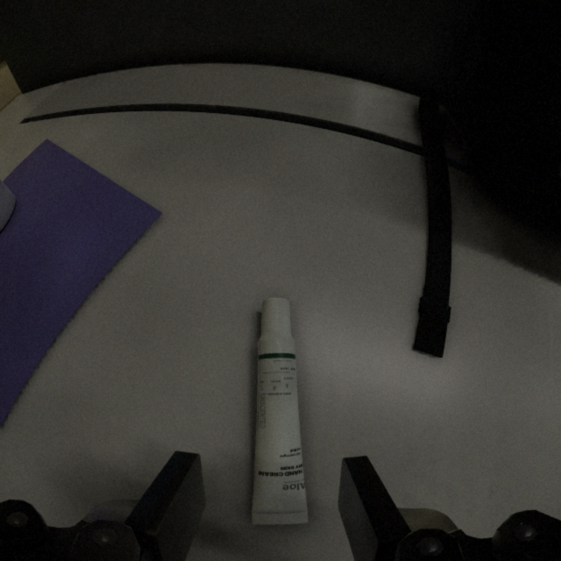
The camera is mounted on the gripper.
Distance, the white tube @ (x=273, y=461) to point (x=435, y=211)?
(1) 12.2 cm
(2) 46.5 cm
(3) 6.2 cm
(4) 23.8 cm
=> (4)
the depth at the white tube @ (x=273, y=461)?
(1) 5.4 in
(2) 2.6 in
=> (1)
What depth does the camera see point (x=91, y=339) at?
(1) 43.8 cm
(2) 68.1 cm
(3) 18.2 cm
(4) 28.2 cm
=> (3)
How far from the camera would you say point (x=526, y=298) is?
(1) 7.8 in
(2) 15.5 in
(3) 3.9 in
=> (1)
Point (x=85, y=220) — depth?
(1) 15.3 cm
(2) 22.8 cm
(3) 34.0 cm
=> (2)
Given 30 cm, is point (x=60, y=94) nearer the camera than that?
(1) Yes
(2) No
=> (2)
